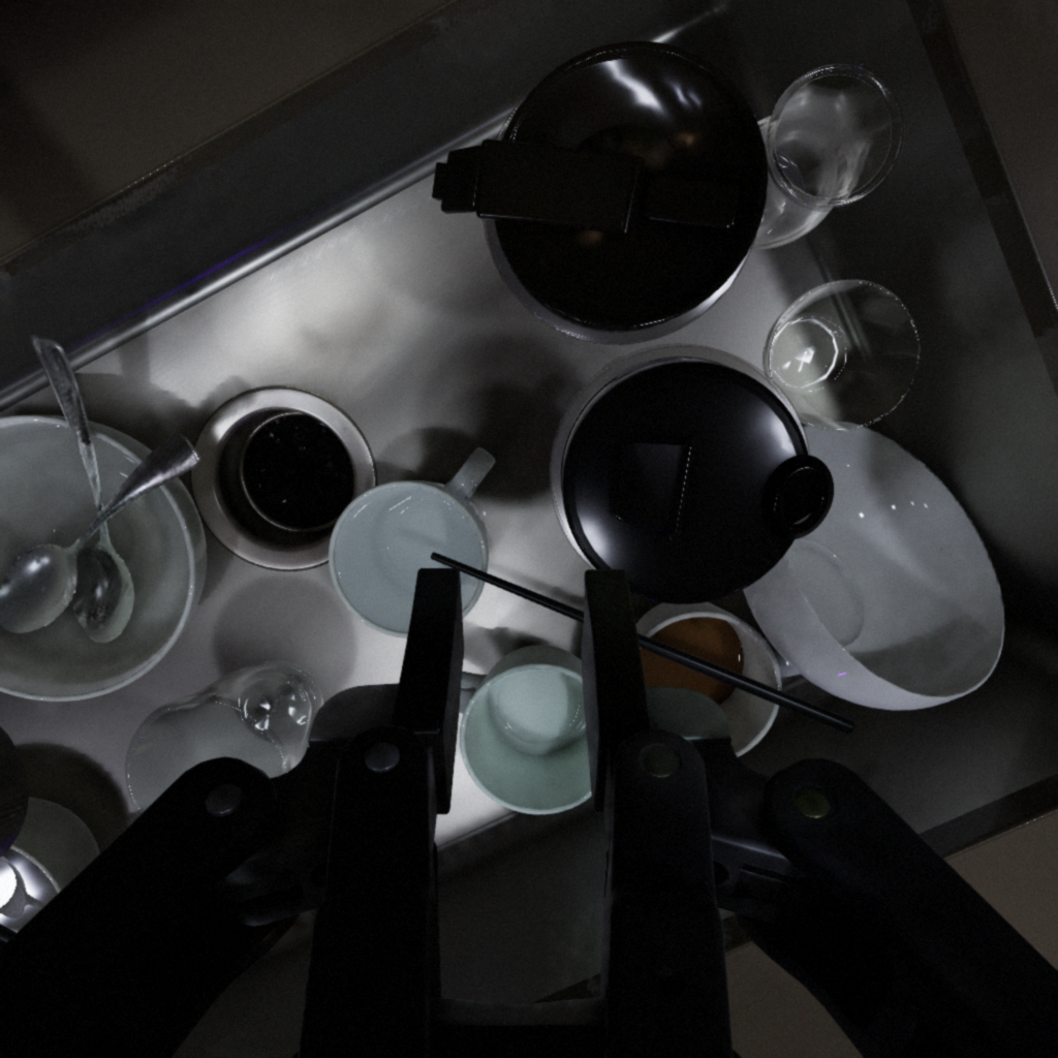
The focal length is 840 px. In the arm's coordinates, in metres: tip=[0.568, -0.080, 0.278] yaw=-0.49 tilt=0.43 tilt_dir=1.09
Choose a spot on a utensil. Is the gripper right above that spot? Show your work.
Utensil: pixel (723, 673)
Spot straight below the gripper: (530, 430)
Gap right in the picture ~ 0.106 m
Gap up in the picture ~ -0.124 m
Picture right, in the arm's axes = (cos(yaw), sin(yaw)) = (cos(-0.49), sin(-0.49)) = (0.882, -0.471)
Picture up, in the arm's axes = (-sin(yaw), cos(yaw)) = (0.471, 0.882)
Move = gap right * picture right + gap up * picture up = 0.106 * (0.882, -0.471) + (-0.124) * (0.471, 0.882) = (0.035, -0.159) m
Goal = tip + move = (0.568, -0.080) + (0.035, -0.159) = (0.603, -0.239) m
Length of the move = sqrt(0.035**2 + (-0.159)**2) = 0.163 m
Lined up (within 0.02 m)? 0.163 >= 0.02, so no
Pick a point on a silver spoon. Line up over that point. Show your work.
Silver spoon: pixel (73, 407)
Spot straight below the gripper: (530, 430)
Gap right in the picture ~ -0.236 m
Gap up in the picture ~ 0.018 m
Picture right, in the arm's axes = (cos(yaw), sin(yaw)) = (cos(-0.49), sin(-0.49)) = (0.882, -0.471)
Picture up, in the arm's axes = (-sin(yaw), cos(yaw)) = (0.471, 0.882)
Move = gap right * picture right + gap up * picture up = -0.236 * (0.882, -0.471) + 0.018 * (0.471, 0.882) = (-0.200, 0.127) m
Goal = tip + move = (0.568, -0.080) + (-0.200, 0.127) = (0.368, 0.047) m
Length of the move = sqrt((-0.200)**2 + 0.127**2) = 0.237 m
Lined up before the move (within 0.02 m)? 0.237 >= 0.02, so no
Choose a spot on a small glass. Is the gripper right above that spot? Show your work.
Small glass: pixel (854, 327)
Spot straight below the gripper: (530, 430)
Gap right in the picture ~ 0.180 m
Gap up in the picture ~ 0.061 m
Picture right, in the arm's axes = (cos(yaw), sin(yaw)) = (cos(-0.49), sin(-0.49)) = (0.882, -0.471)
Picture up, in the arm's axes = (-sin(yaw), cos(yaw)) = (0.471, 0.882)
Move = gap right * picture right + gap up * picture up = 0.180 * (0.882, -0.471) + 0.061 * (0.471, 0.882) = (0.187, -0.031) m
Goal = tip + move = (0.568, -0.080) + (0.187, -0.031) = (0.755, -0.111) m
Length of the move = sqrt(0.187**2 + (-0.031)**2) = 0.190 m
Lined up (within 0.02 m)? 0.190 >= 0.02, so no
